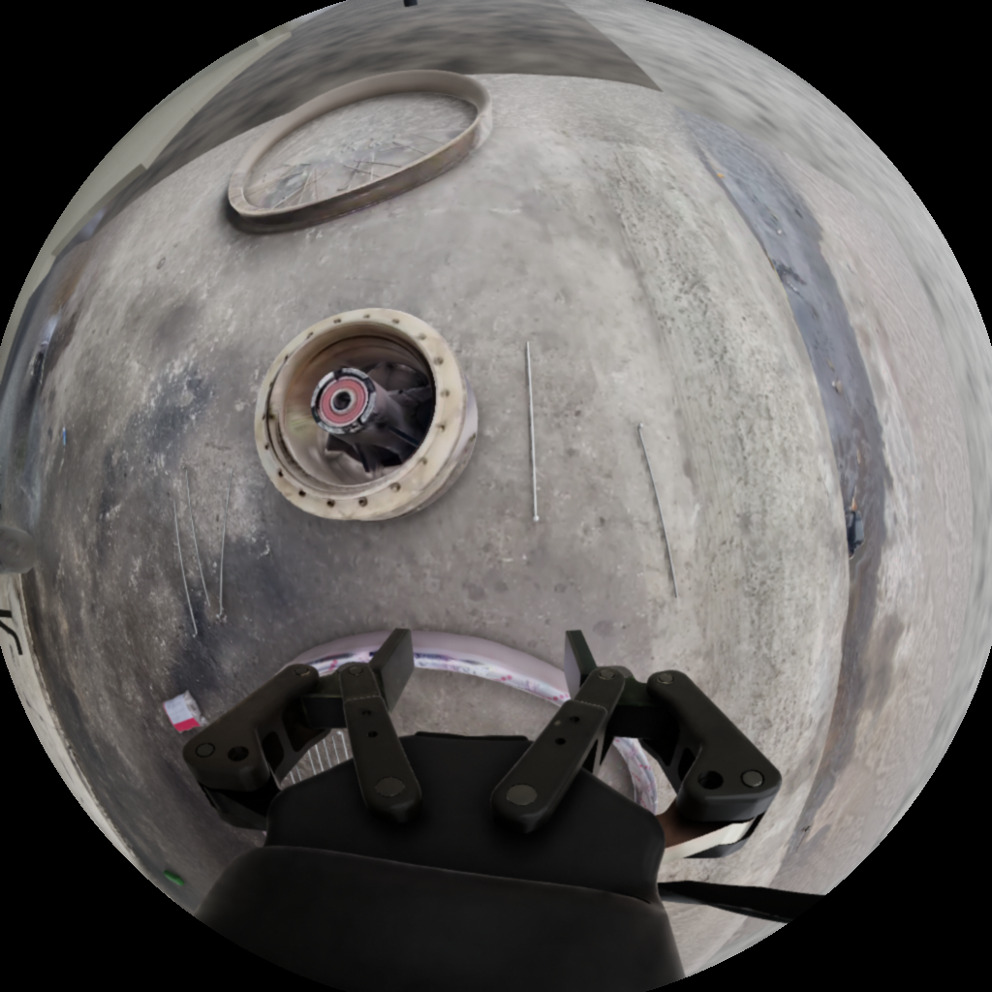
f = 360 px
What left-right shift would put the TCP in line with the beige wheel hub located at (x=386, y=401) (inches)?
3.1 to the left
Where's pixel (x=384, y=421) relative to the claw, left or right?
left
what move, relative to the hand itself, reaches pixel (x=402, y=441)
[inches]
3.1 to the left, then 4.0 up, then 5.1 forward
How far is pixel (x=320, y=508) from the end of the gripper fingers (inches)?
5.9
How far up or down in the gripper frame must the TCP shift to be aligned with the beige wheel hub located at (x=386, y=401) (inches)?
5.0 up
Quick check: fingertips to the beige wheel hub located at (x=386, y=401), along the approach axis, how far (inches)?
3.5
Up or down from the gripper's aim in the wrist cam: how far to pixel (x=384, y=421) (inches)?
4.5 up
